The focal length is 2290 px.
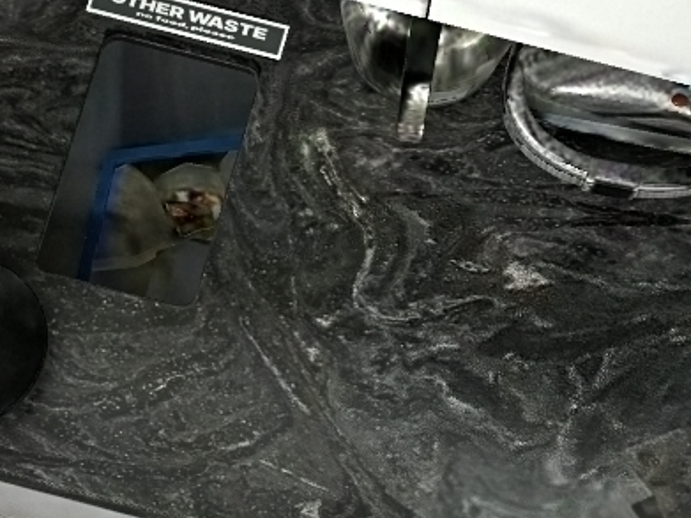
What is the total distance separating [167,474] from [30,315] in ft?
0.580

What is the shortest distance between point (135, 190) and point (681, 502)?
0.694m

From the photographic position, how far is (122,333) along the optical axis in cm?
197.8

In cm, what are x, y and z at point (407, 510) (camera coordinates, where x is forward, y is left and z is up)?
(193.9, -5.2, -21.2)

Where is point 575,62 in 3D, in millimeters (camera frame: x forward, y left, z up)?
(1973, -197, 169)

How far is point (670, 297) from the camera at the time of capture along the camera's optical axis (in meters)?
2.009

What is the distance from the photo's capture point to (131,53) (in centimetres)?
233.8

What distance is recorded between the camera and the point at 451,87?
6.536 ft

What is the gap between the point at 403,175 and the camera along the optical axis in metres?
2.035

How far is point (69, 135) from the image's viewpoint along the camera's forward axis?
2.034 metres

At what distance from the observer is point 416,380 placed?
197.6 cm

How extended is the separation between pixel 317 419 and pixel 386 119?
0.931 ft

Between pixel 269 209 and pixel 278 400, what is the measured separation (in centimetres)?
17.4

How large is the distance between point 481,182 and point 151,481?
1.297 feet

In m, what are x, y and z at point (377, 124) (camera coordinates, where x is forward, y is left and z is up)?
(2.049, -0.028, 0.120)

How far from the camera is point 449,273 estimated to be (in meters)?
2.008

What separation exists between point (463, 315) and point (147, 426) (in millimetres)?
291

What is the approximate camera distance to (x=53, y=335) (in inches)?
77.78
